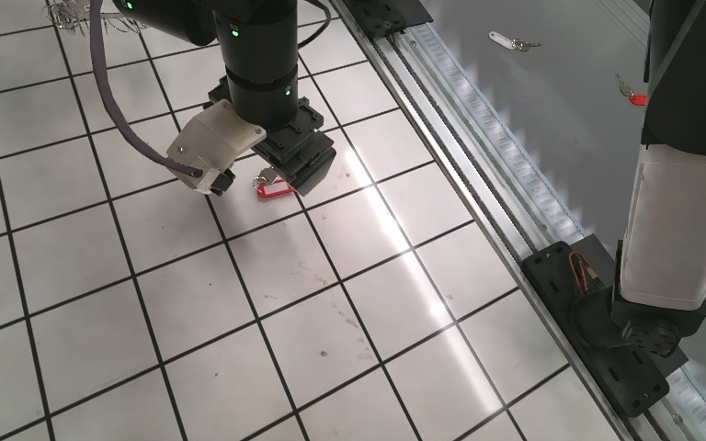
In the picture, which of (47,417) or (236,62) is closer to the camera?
(236,62)

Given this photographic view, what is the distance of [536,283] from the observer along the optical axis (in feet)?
1.549

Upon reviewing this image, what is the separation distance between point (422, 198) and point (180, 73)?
37.6cm

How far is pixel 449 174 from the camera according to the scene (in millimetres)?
538

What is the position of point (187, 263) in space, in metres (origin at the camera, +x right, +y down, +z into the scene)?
(-0.184, 0.047, 0.430)

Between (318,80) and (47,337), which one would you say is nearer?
(47,337)

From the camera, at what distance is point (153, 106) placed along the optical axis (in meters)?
0.510

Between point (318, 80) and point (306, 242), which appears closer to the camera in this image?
point (306, 242)

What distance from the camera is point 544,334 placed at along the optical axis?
1.501 feet

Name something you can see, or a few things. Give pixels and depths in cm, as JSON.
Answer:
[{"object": "key", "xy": [511, 46], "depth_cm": 66.0}]

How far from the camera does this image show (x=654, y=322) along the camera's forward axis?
0.336 metres

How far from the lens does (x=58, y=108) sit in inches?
19.16

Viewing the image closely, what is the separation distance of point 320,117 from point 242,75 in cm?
8.5

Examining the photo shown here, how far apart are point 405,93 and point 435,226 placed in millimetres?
230

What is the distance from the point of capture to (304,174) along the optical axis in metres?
0.365

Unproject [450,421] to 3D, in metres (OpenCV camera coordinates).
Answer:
(0.102, 0.209, 0.402)

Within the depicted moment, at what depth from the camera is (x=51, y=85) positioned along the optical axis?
0.499 metres

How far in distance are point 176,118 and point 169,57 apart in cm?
11.0
